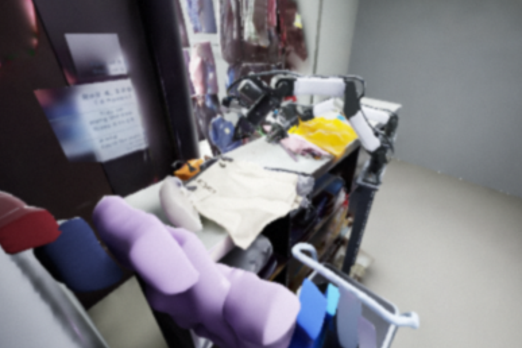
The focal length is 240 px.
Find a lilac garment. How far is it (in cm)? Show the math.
Pixel: (166, 255)
Endpoints: (95, 228), (289, 341)
Size in pixels = √((289 - 95)² + (341 - 228)²) = 225 px
Actual size ≈ 42.5 cm
Distance = focal length · actual size / size in pixels = 240 · 42.5 / 225 = 45.3 cm
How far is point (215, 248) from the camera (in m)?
0.724
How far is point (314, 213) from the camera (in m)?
1.510
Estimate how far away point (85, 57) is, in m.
0.713
